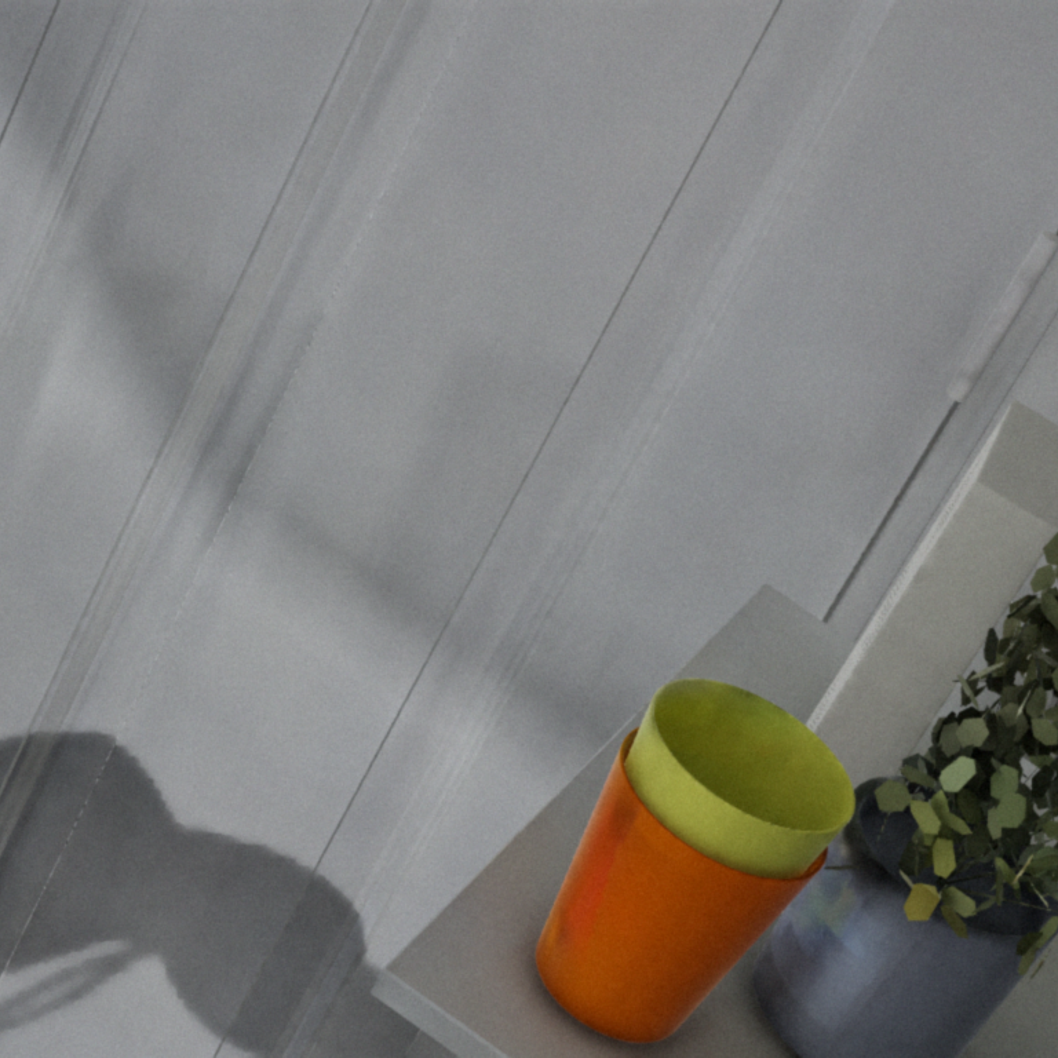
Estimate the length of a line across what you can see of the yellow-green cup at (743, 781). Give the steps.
Real size ≈ 7.3 cm
Edge pixels: (642, 721), (835, 837)
Size in the image = √((835 − 642)² + (837 − 721)²) = 225 px
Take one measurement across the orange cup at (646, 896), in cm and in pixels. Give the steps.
Real size ≈ 6.5 cm
Edge pixels: (576, 852), (741, 957)
Size in the image = √((741 − 576)² + (957 − 852)²) = 196 px
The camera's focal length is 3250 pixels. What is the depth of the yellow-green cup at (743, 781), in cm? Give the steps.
Distance = focal length × real size ÷ size in the image = 3250 × 7.3 ÷ 225 = 105.4 cm
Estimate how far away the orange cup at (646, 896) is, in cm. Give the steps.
Distance = focal length × real size ÷ size in the image = 3250 × 6.5 ÷ 196 = 107.8 cm
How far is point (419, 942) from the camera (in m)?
1.09
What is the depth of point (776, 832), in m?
1.04
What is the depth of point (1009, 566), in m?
1.18
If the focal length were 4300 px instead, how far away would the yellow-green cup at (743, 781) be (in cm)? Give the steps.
Distance = focal length × real size ÷ size in the image = 4300 × 7.3 ÷ 225 = 139.5 cm
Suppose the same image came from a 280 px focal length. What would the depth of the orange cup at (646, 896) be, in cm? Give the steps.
Distance = focal length × real size ÷ size in the image = 280 × 6.5 ÷ 196 = 9.3 cm
